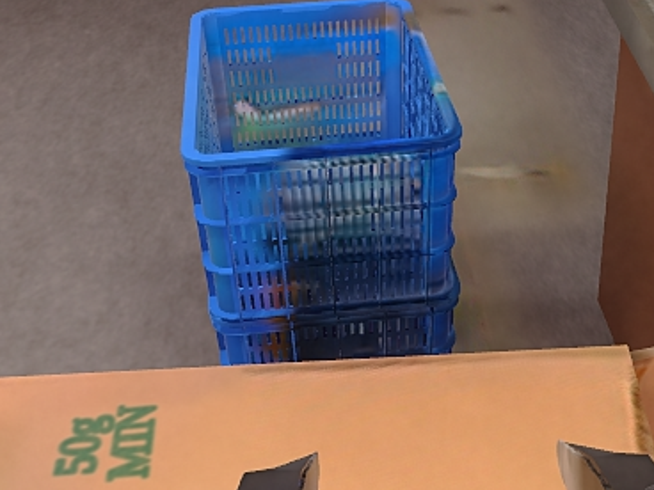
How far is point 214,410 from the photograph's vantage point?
0.427 metres

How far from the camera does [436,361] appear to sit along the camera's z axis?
0.442m

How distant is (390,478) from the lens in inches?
15.40

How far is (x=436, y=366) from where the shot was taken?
1.442 ft

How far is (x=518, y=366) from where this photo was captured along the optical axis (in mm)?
436

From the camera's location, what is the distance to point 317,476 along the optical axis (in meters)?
0.226

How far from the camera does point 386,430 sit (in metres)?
0.411

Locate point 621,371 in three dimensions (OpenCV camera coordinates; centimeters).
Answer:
(12.2, 5.3, 42.9)

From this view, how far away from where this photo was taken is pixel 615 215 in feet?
6.459

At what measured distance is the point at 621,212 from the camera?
1.929 m
